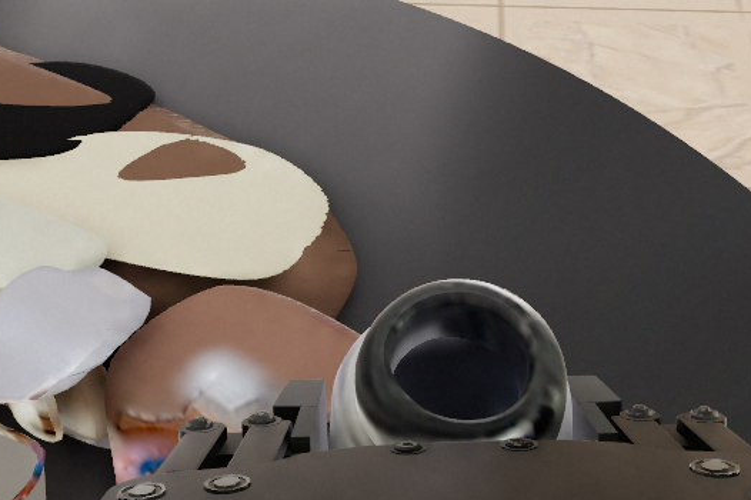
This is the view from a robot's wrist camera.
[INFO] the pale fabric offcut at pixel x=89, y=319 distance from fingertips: 15.4 cm
